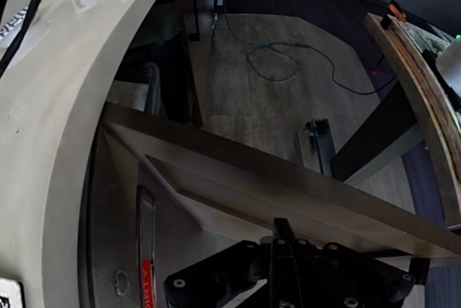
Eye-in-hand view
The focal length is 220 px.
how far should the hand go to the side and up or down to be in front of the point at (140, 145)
12.9 cm left, 6.7 cm up.
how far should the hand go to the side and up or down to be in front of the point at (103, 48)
16.2 cm left, 16.8 cm up.
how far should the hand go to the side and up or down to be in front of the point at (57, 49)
24.7 cm left, 19.4 cm up.
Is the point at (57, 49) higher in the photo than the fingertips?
Yes.
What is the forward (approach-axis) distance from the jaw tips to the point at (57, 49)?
3.1 cm.
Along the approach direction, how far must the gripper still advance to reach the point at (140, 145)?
4.4 cm.
